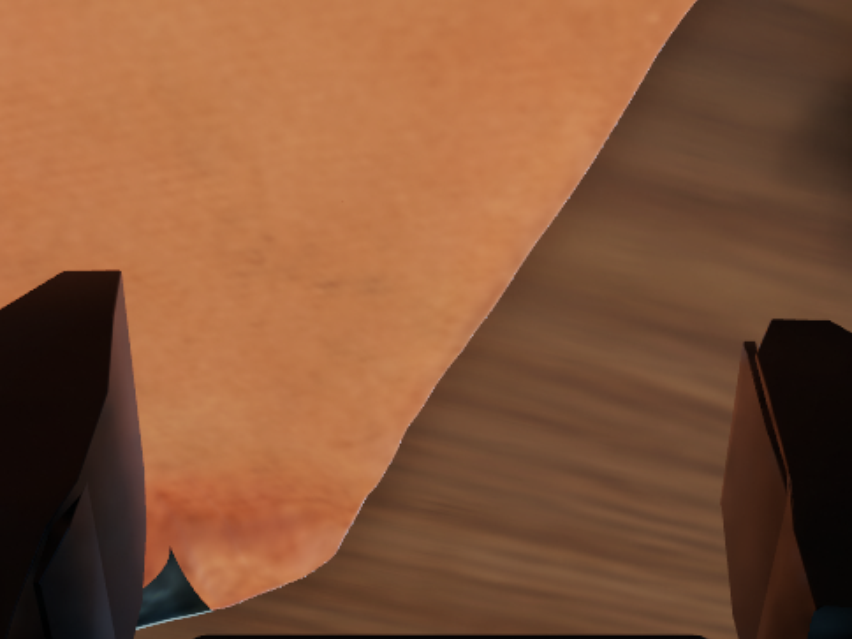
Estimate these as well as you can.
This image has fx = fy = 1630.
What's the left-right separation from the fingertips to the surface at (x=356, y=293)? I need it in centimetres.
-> left 0.9 cm
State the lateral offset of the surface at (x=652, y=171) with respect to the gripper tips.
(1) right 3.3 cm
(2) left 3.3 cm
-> (1) right 3.3 cm
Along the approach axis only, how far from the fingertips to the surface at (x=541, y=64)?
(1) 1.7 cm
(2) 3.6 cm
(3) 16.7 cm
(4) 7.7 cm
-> (4) 7.7 cm
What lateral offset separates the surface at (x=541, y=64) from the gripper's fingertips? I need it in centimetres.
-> right 1.6 cm
